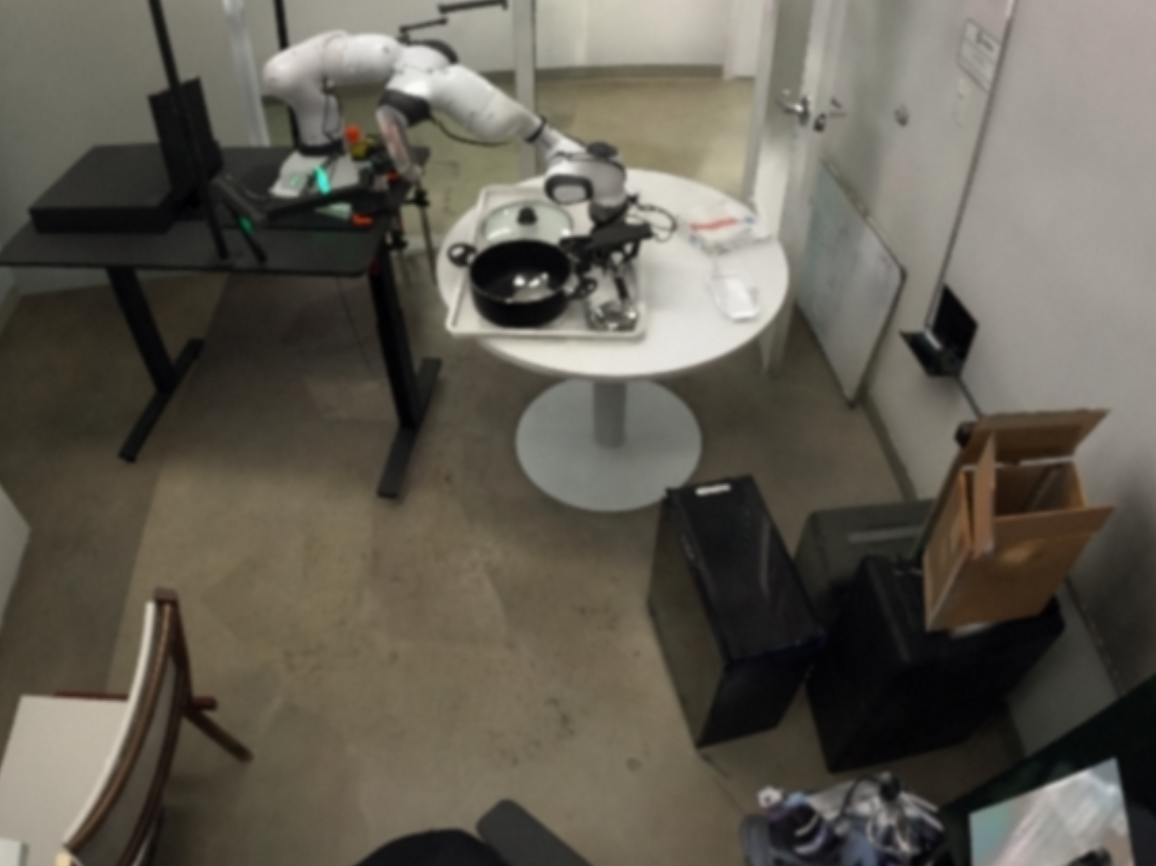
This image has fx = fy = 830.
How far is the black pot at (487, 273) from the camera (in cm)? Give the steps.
True span: about 28.3 cm
Edges: (469, 288), (595, 279)
Apparent span = sqrt((595 - 469)^2 + (288 - 279)^2) = 126 px
Depth = focal length * true span / apparent span = 830 * 28.3 / 126 = 186.4 cm
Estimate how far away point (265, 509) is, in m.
2.36
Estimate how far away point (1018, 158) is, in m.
1.69
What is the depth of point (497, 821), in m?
1.24
